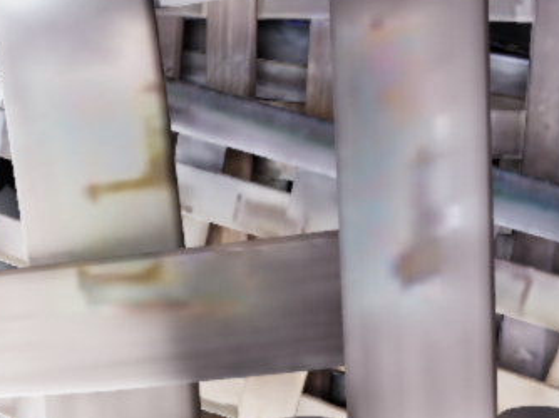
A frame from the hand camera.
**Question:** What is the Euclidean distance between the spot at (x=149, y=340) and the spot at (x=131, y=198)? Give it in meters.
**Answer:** 0.032 meters

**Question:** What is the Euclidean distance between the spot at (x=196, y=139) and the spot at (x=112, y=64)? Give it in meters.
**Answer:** 0.210 meters

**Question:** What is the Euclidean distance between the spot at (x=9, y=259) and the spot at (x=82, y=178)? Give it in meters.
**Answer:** 0.297 meters

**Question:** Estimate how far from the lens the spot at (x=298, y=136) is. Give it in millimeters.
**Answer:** 289 millimeters

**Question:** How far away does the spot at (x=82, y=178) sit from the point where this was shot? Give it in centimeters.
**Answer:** 11.8 centimeters

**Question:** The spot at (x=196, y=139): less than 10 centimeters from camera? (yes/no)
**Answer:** no

